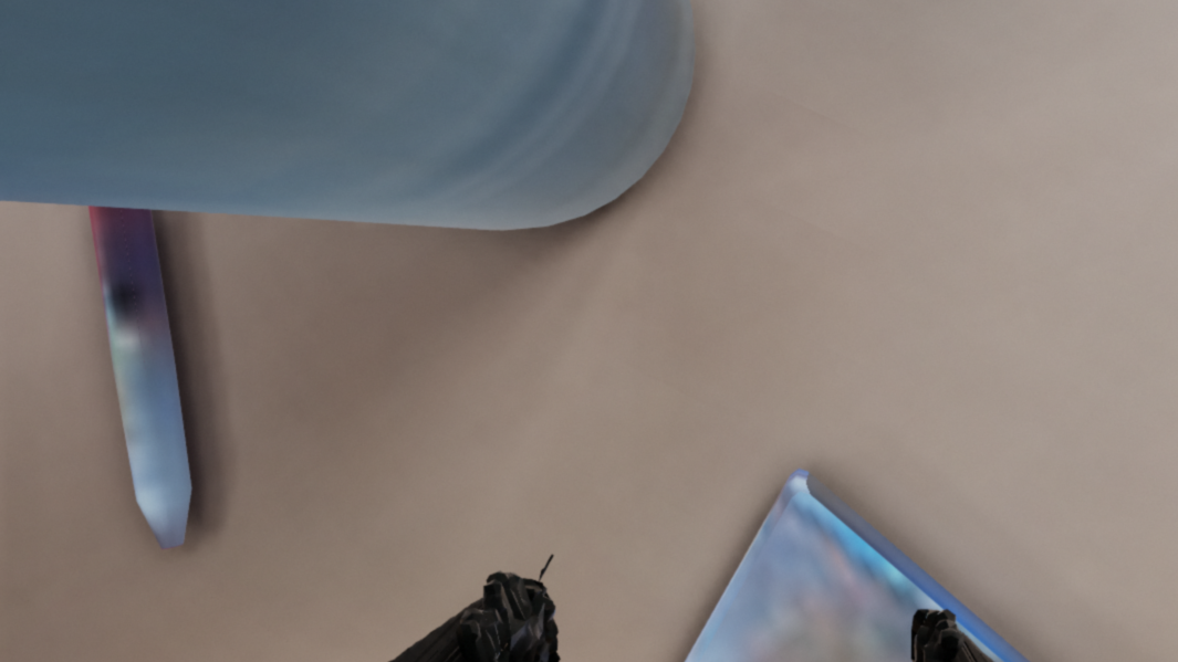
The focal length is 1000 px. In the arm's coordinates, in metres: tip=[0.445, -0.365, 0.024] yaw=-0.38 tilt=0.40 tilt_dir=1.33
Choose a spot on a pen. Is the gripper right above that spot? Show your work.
Pen: pixel (155, 360)
Where the gripper would land: (784, 449)
Gap right in the picture ~ -0.135 m
Gap up in the picture ~ 0.006 m
Picture right, in the arm's axes = (cos(yaw), sin(yaw)) = (cos(-0.38), sin(-0.38)) = (0.929, -0.371)
Picture up, in the arm's axes = (-sin(yaw), cos(yaw)) = (0.371, 0.929)
Move = gap right * picture right + gap up * picture up = -0.135 * (0.929, -0.371) + 0.006 * (0.371, 0.929) = (-0.123, 0.056) m
Target = tip + move = (0.445, -0.365) + (-0.123, 0.056) = (0.322, -0.309) m
Distance to move = sqrt((-0.123)**2 + 0.056**2) = 0.135 m
Lined up (within 0.02 m)? 0.135 >= 0.02, so no
